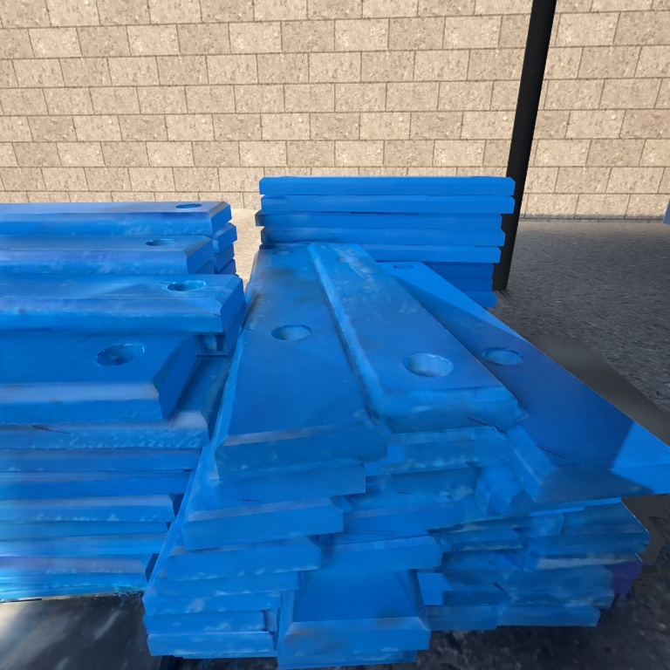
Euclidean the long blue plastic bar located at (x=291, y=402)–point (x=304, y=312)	0.18 meters.
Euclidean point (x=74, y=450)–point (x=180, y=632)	0.18 meters.
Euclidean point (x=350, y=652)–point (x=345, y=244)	0.66 meters.
